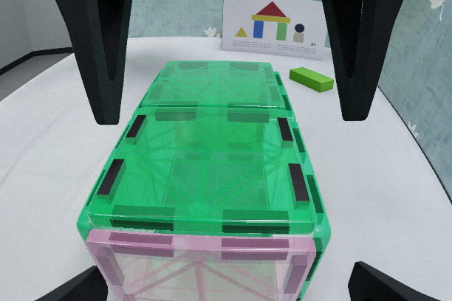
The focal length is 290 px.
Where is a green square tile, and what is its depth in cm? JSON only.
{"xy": [194, 187], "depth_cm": 9.7}
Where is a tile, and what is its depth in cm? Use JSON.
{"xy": [250, 88], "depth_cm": 15.9}
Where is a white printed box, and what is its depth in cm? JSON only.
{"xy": [261, 13], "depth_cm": 45.2}
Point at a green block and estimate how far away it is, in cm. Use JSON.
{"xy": [313, 77], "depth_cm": 37.7}
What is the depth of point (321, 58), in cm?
48.4
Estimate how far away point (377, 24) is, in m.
0.073
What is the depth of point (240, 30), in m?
0.479
